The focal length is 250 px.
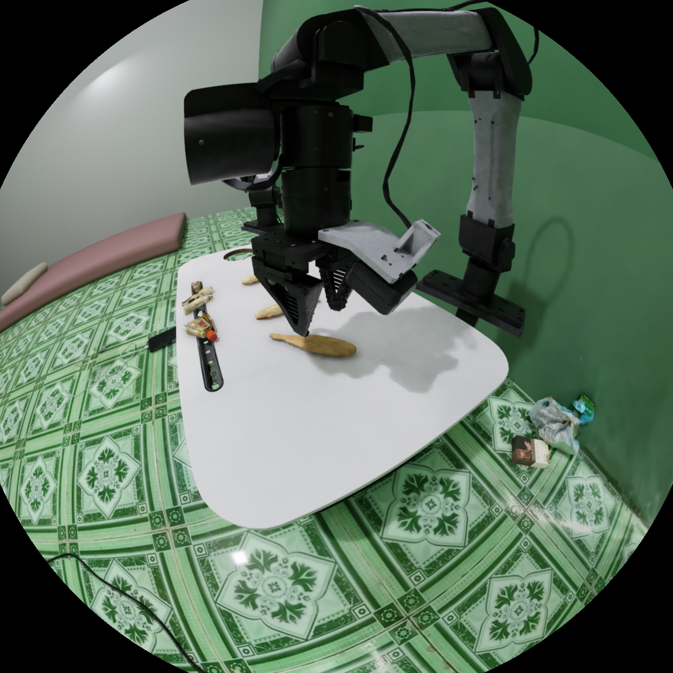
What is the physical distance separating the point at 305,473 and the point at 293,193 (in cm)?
21.8

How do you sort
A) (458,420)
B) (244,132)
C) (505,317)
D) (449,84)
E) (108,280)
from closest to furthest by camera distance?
1. (244,132)
2. (458,420)
3. (505,317)
4. (449,84)
5. (108,280)

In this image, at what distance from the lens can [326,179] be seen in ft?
0.518

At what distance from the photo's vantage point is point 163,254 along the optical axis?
1269mm

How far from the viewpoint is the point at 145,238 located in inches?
51.19

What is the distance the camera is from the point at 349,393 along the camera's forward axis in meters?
0.248

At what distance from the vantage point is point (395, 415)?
0.228 meters

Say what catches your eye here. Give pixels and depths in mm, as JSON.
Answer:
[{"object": "flat brown wooden paddle", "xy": [317, 343], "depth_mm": 292}]

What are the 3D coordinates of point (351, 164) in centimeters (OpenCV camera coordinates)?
(1.2, -13.5, 16.7)

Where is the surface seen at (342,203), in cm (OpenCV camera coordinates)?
(0.4, -10.3, 17.6)

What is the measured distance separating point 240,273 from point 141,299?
78.2cm

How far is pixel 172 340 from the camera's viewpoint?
66.2 cm

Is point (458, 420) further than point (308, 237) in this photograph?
Yes

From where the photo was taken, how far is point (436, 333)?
0.327 m

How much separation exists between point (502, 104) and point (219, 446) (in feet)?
1.579

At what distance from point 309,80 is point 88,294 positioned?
1657 mm

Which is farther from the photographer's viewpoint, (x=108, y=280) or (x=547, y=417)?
(x=108, y=280)

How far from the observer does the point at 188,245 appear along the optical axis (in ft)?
4.588
